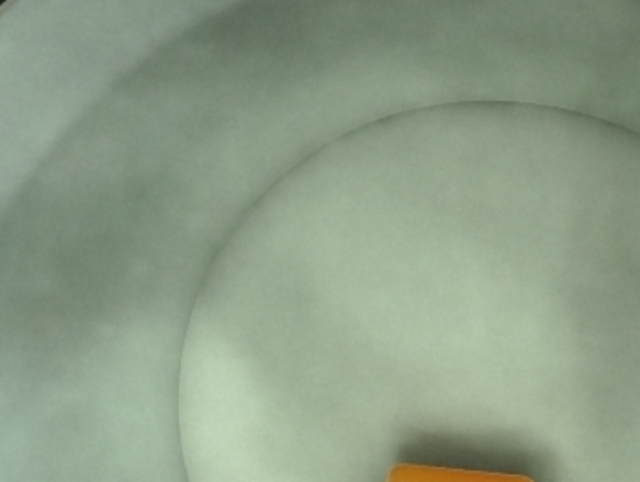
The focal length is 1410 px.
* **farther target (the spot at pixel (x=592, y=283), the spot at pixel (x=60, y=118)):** the spot at pixel (x=592, y=283)
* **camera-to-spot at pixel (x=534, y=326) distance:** 7 in
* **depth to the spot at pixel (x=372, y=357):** 8 in
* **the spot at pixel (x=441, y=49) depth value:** 7 in
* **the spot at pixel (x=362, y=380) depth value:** 8 in
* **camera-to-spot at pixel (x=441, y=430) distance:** 8 in
